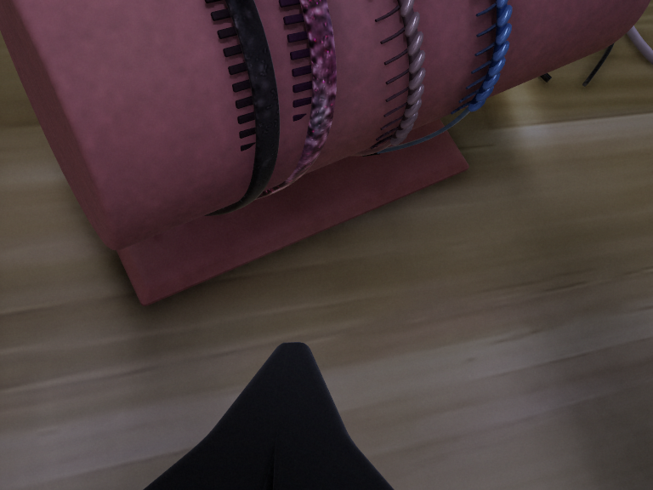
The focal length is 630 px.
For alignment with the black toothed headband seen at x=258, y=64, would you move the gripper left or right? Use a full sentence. With respect to the fingers, the black toothed headband seen at x=258, y=64 is located on the left.
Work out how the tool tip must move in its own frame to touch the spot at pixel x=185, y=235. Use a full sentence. Shift 78 mm to the left, 111 mm down and 247 mm forward.
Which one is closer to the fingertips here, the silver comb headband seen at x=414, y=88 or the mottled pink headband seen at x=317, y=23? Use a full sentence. Between the silver comb headband seen at x=414, y=88 and the mottled pink headband seen at x=317, y=23, my fingertips are closest to the mottled pink headband.
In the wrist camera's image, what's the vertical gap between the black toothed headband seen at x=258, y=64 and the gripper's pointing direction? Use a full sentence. Measured in the wrist cam image, the black toothed headband seen at x=258, y=64's vertical distance from the end effector's aim line is 19 mm up.
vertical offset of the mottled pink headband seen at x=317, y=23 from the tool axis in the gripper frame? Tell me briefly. You'd move 29 mm up.
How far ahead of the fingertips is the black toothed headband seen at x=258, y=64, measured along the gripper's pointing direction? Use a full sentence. Projected onto the approach axis, the distance from the fingertips to the black toothed headband seen at x=258, y=64 comes to 123 mm.
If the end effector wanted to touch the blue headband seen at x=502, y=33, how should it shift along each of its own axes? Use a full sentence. Shift 74 mm to the right, 17 mm up and 177 mm forward.
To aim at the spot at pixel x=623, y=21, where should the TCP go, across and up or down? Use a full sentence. Getting the TCP in line with the spot at pixel x=623, y=21 takes 148 mm to the right and 11 mm up.
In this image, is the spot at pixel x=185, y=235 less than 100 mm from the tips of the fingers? No.
